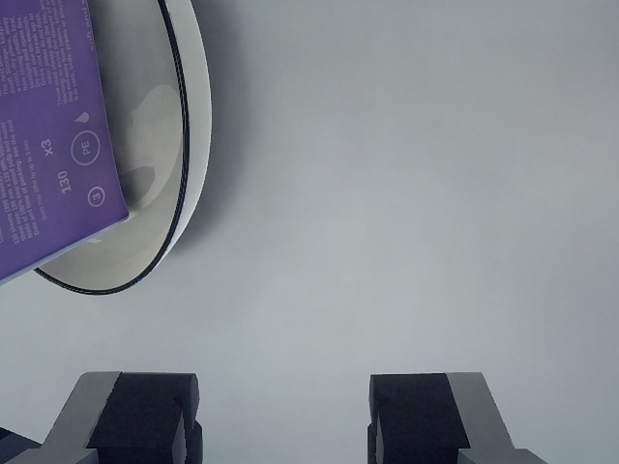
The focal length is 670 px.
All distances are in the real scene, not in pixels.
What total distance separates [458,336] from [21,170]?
0.16 metres

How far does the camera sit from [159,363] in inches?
13.10

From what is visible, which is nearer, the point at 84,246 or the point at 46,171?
the point at 46,171

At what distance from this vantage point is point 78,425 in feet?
0.25

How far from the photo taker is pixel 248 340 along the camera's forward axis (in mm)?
284

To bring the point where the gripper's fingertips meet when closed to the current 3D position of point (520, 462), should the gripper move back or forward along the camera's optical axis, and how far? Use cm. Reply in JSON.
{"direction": "back", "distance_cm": 2.4}

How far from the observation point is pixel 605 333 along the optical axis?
0.19 m

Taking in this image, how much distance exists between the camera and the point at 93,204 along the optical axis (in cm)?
26.0

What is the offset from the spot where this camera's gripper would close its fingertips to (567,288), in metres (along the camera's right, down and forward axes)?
(0.076, -0.009, 0.095)

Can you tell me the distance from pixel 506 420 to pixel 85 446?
0.17 metres

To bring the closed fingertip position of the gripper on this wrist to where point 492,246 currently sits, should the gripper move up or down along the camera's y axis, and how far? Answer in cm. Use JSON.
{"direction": "up", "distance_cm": 2.1}

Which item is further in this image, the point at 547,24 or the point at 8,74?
the point at 8,74

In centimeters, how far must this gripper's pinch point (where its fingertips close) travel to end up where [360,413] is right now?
17.0

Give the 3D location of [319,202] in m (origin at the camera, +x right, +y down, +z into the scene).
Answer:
(0.004, -0.010, 0.235)

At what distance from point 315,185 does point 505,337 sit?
0.08 m

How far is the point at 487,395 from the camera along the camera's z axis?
0.270 ft

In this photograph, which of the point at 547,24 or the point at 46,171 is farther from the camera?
the point at 46,171

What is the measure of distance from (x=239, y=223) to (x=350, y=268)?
2.07 inches

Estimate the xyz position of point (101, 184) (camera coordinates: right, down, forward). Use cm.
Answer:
(-8.1, -1.9, 26.2)

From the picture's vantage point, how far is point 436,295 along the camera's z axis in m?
0.22

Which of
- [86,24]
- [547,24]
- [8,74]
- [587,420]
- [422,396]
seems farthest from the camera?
[86,24]

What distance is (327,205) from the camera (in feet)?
0.77

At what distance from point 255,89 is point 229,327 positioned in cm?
10.6

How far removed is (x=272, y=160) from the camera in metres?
0.24

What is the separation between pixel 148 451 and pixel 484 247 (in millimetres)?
147

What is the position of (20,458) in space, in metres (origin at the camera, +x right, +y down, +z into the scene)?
(-0.031, 0.024, 0.072)

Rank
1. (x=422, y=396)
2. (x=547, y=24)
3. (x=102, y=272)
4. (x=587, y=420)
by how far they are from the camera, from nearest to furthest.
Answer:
(x=422, y=396), (x=547, y=24), (x=587, y=420), (x=102, y=272)
